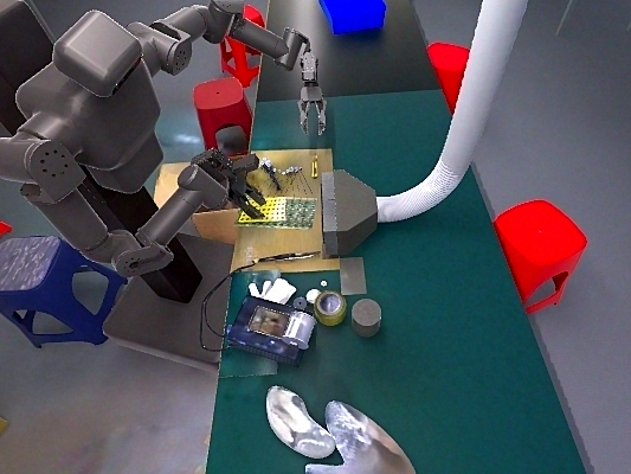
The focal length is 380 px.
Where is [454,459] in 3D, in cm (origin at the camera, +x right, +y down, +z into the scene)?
(31.9, 50.9, 85.7)

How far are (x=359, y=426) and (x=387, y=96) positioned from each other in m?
1.352

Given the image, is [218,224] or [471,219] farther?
[218,224]

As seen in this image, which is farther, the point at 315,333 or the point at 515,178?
the point at 515,178

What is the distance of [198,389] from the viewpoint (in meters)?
1.739

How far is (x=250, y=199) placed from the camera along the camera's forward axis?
53.80 inches

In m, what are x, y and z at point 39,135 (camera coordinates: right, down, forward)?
(-0.535, -0.197, 0.753)

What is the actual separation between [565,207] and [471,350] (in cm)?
164.0

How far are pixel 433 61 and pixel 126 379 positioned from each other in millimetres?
2477

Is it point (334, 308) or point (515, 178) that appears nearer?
point (334, 308)

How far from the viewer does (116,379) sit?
179.8 cm

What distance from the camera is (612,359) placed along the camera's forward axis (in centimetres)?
165.5

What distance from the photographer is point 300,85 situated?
1.784 meters

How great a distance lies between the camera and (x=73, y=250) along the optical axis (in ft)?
5.832

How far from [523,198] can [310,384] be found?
188.4 centimetres

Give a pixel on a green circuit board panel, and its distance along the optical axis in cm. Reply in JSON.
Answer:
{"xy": [295, 224], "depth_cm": 129.0}

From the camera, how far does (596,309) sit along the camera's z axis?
1.795 metres

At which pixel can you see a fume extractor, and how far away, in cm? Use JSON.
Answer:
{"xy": [346, 217], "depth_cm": 113.0}

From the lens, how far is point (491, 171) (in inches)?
93.83
